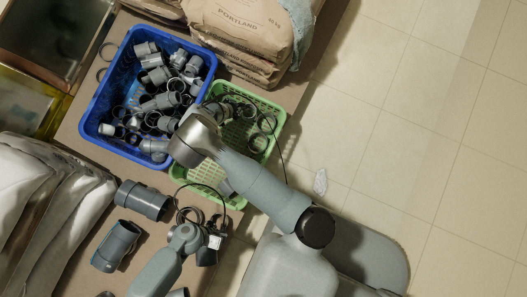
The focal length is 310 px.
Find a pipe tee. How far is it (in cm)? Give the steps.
Pixel: (145, 199)
Endpoints: (118, 188), (166, 210)
Span in pixels = √((166 - 118)² + (210 - 188)²) = 53 px
True span ≈ 21.2 cm
Depth = focal length × true span / span in pixels = 310 × 21.2 / 53 = 124.0 cm
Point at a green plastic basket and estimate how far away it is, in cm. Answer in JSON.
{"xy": [176, 174], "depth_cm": 125.5}
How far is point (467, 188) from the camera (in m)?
1.537
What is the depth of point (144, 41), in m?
1.328
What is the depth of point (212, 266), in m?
1.305
